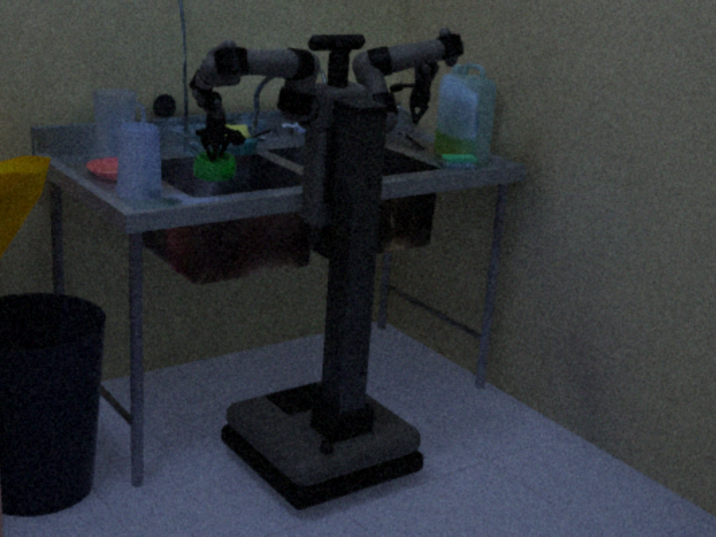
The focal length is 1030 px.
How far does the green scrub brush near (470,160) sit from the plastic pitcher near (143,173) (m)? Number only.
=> 1.20
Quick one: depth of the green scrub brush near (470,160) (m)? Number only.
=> 3.63
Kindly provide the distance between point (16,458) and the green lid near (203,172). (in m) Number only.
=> 0.97
